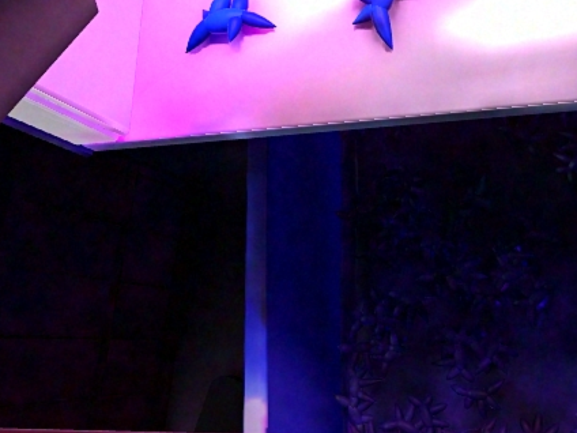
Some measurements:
Q1. Estimate the depth separation of pixel (x=520, y=200) relative to pixel (x=332, y=3). Use millimetres. Tell me briefly.
A1. by 231 millimetres

Q2. What's the depth to pixel (x=42, y=36) in millimetres? Tell me briefly.
A2. Pixel (x=42, y=36) sits about 88 millimetres away.

Q3. What is the depth value of pixel (x=540, y=409) in millimetres? Tell me briefly.
A3. It's roughly 458 millimetres from the lens.

Q4. Verify: pixel (x=34, y=271) has smaller depth from the camera than pixel (x=506, y=109).
A4. no

Q5. Pixel (x=540, y=409) and pixel (x=34, y=271): distance in millimetres? Tell me briefly.
A5. approx 757 millimetres

